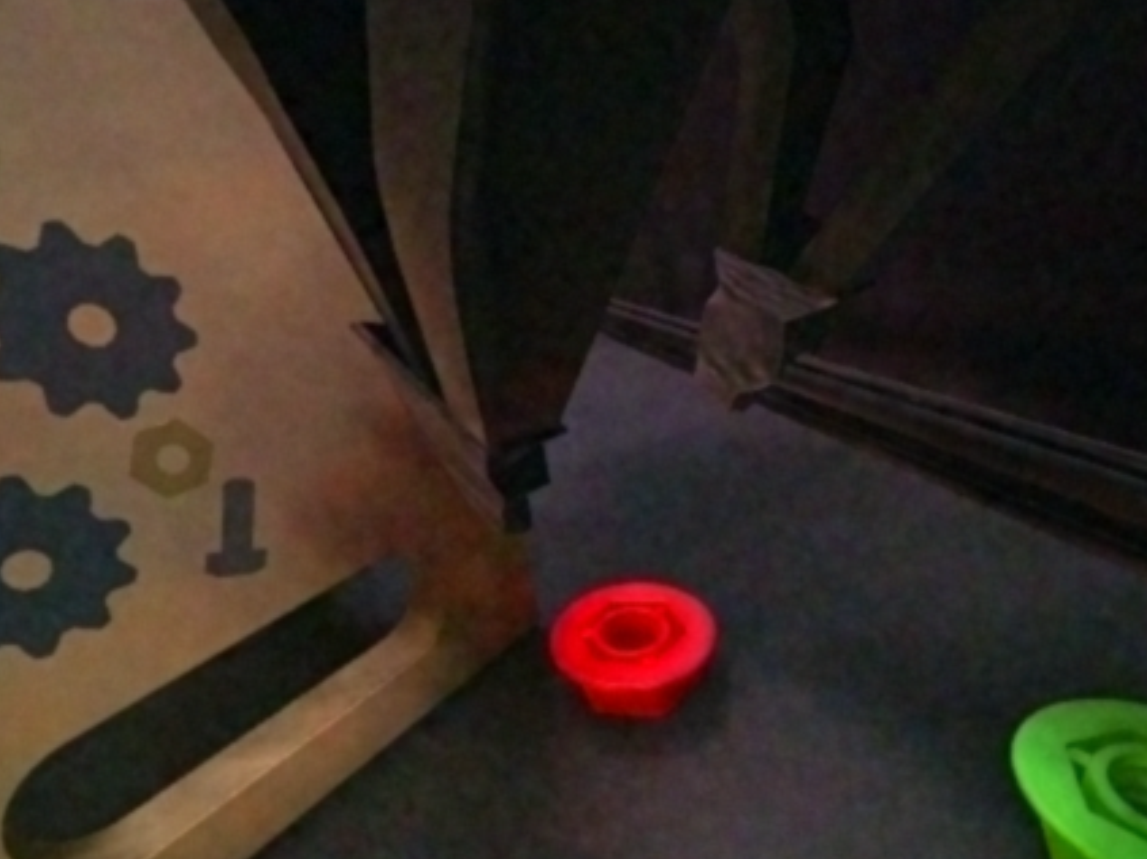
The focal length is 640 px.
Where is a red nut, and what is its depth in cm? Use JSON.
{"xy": [660, 643], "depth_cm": 12.9}
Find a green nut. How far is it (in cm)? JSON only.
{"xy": [1069, 770], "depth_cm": 9.1}
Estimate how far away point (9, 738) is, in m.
0.08
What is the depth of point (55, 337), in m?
0.08
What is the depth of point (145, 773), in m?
0.14
